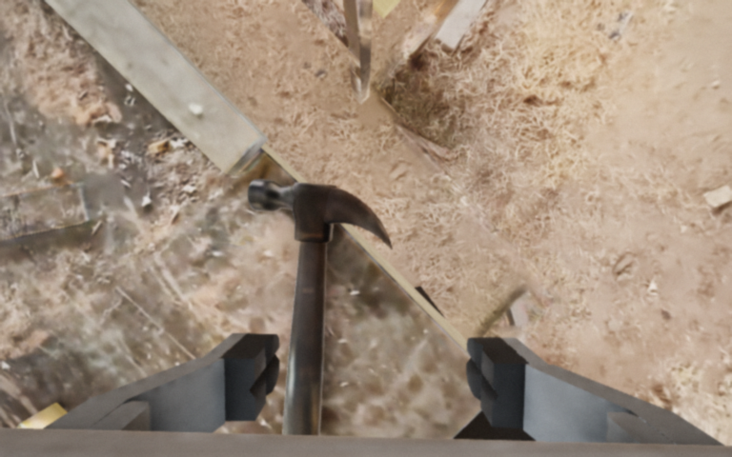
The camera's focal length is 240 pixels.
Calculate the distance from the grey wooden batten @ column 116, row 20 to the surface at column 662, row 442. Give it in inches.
Just about 15.1 in.

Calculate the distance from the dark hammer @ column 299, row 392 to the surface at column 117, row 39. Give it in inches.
Just about 13.7 in.

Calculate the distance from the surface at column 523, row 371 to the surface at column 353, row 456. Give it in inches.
Just about 2.2 in.

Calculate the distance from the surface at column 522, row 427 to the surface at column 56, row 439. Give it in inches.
Just about 3.6 in.

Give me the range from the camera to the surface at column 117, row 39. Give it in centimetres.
I'd estimate 20.8 cm.

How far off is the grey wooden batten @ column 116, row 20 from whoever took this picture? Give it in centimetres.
20.8 cm or so.

